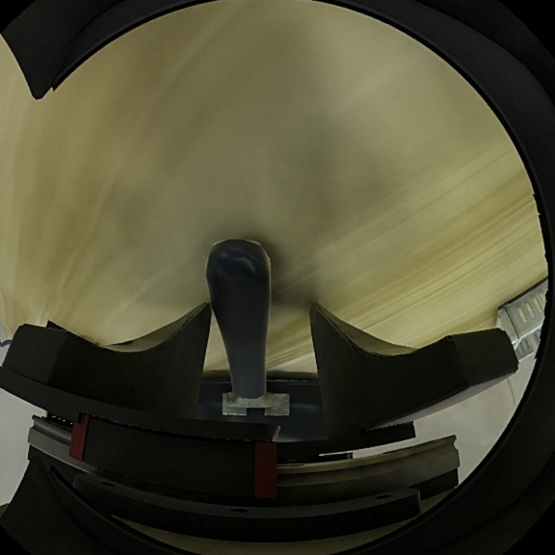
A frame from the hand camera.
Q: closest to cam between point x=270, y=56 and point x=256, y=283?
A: Point x=270, y=56.
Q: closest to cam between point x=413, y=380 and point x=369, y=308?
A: Point x=413, y=380.
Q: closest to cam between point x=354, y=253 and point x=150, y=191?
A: Point x=150, y=191.
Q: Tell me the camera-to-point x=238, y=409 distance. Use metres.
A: 0.214 metres.
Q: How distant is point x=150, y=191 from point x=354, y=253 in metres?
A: 0.098 metres.
